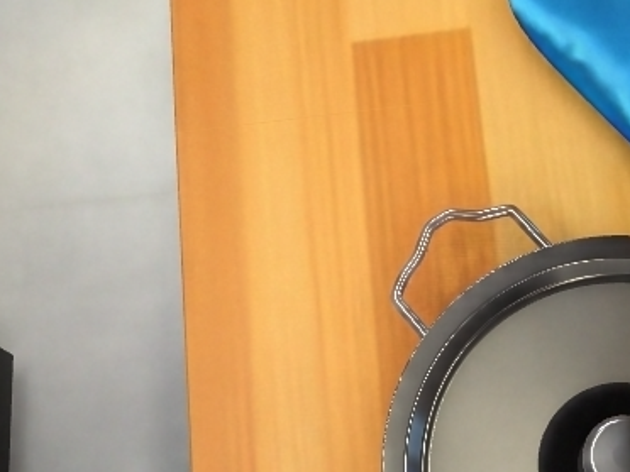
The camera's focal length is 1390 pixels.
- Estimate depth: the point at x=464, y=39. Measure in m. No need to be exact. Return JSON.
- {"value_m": 0.35}
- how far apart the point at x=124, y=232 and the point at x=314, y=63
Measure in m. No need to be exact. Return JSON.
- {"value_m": 0.64}
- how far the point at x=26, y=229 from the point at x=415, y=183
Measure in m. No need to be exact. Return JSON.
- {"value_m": 0.69}
